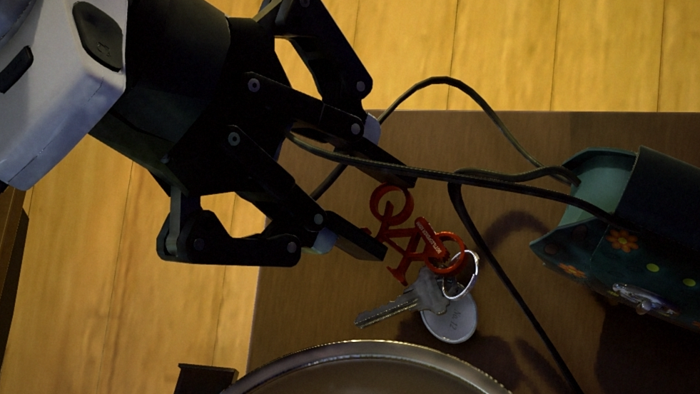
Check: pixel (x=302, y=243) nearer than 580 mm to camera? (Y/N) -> N
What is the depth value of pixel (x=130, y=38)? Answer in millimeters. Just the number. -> 802
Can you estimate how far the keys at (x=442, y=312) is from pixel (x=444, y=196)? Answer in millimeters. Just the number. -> 72
